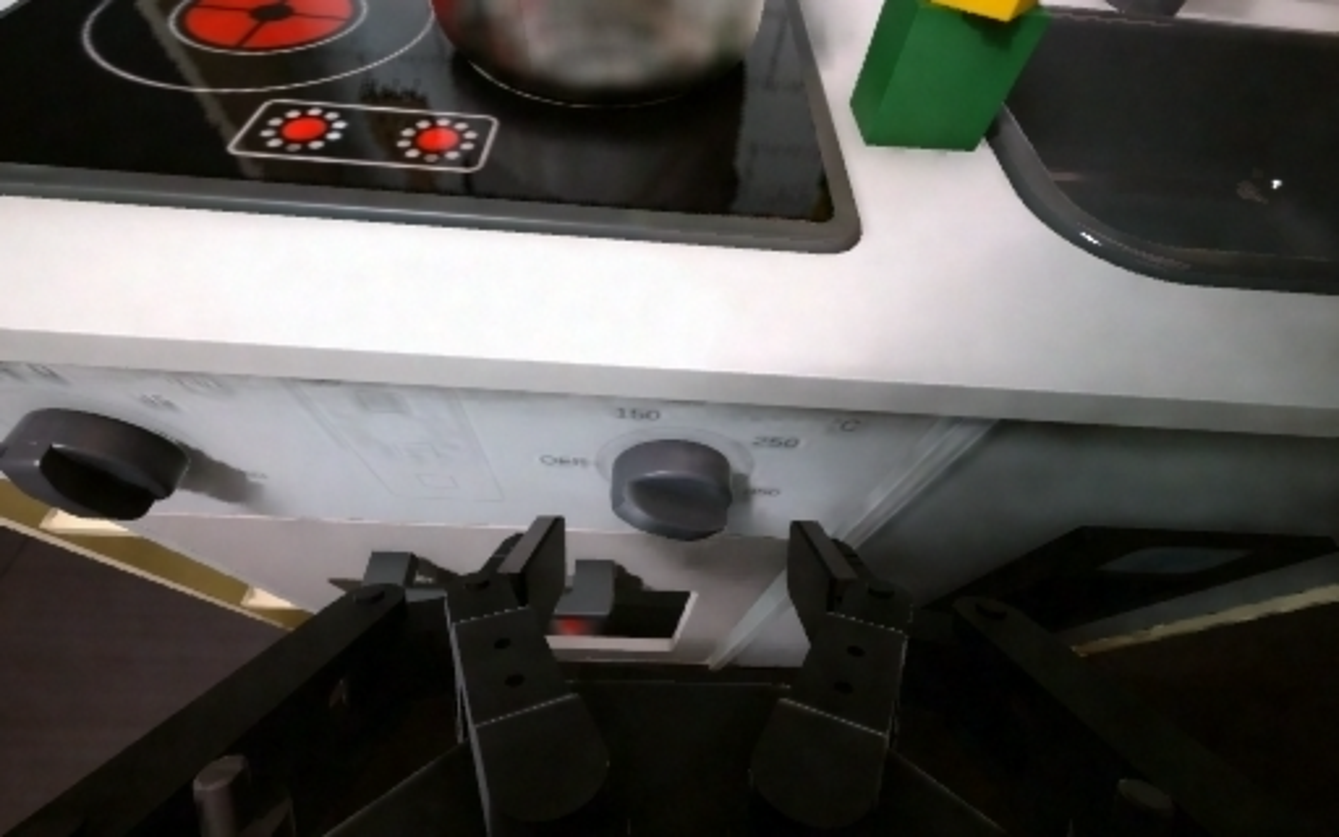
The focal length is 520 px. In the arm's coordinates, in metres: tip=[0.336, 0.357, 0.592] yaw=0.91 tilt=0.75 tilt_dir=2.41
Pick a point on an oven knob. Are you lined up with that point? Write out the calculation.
Oven knob: at (670, 493)
Going straight down, the gripper lands at: (638, 701)
Offset right in the image: about -0.002 m
Offset up in the image: about 0.019 m
Image right, in the arm's axes = (cos(yaw), sin(yaw)) = (cos(0.91), sin(0.91)) = (0.614, 0.790)
Image up, in the arm's axes = (-sin(yaw), cos(yaw)) = (-0.790, 0.614)
Move = offset right * image right + offset up * image up = -0.002 * (0.614, 0.790) + 0.019 * (-0.790, 0.614) = (-0.016, 0.010) m
New position = tip + move = (0.336, 0.357) + (-0.016, 0.010) = (0.320, 0.367) m
Distance to move = sqrt((-0.016)^2 + 0.010^2) = 0.019 m
Lined up (within 0.02 m)? 0.019 < 0.02, so yes
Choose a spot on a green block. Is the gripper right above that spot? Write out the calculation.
Green block: at (942, 61)
Going straight down, the gripper lands at: (638, 701)
Offset right in the image: about 0.067 m
Offset up in the image: about 0.119 m
Image right, in the arm's axes = (cos(yaw), sin(yaw)) = (cos(0.91), sin(0.91)) = (0.614, 0.790)
Image up, in the arm's axes = (-sin(yaw), cos(yaw)) = (-0.790, 0.614)
Move = offset right * image right + offset up * image up = 0.067 * (0.614, 0.790) + 0.119 * (-0.790, 0.614) = (-0.053, 0.126) m
New position = tip + move = (0.336, 0.357) + (-0.053, 0.126) = (0.283, 0.483) m
Distance to move = sqrt((-0.053)^2 + 0.126^2) = 0.137 m
Lined up (within 0.02 m)? 0.137 >= 0.02, so no
